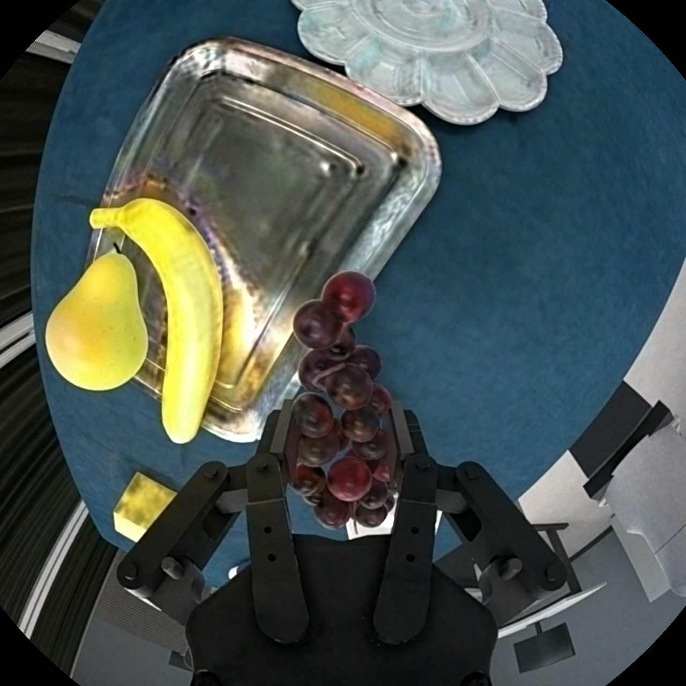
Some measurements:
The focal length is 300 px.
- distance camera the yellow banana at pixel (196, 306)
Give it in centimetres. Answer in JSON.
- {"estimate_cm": 15.6}
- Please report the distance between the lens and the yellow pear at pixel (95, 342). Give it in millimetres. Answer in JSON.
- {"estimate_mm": 128}
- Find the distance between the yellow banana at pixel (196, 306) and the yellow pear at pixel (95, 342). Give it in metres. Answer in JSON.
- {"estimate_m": 0.066}
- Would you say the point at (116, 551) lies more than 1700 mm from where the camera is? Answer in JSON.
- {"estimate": false}
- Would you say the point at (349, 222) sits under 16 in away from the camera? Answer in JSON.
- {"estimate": true}
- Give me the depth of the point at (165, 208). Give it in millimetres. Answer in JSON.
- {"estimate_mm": 139}
